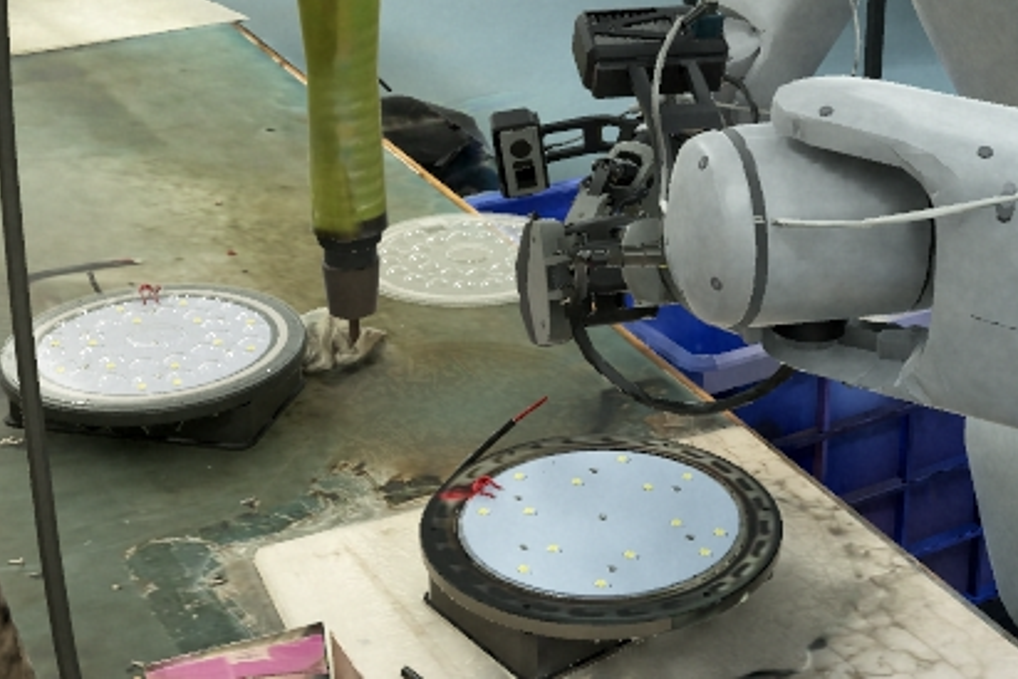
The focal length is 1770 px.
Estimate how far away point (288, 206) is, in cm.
160.0
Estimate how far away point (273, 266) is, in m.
1.469
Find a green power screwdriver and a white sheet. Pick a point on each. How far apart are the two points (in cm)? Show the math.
Green power screwdriver: at (350, 117), depth ≈ 79.3 cm
White sheet: at (78, 16), depth ≈ 219.3 cm
Offset in the image plane ≈ 63.4 cm
Depth offset = 219.3 − 79.3 = 140.0 cm
Straight-line distance = √(offset in the image plane² + depth offset²) = √(63.4² + 140.0²) = 153.7 cm
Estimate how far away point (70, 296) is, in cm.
140.0
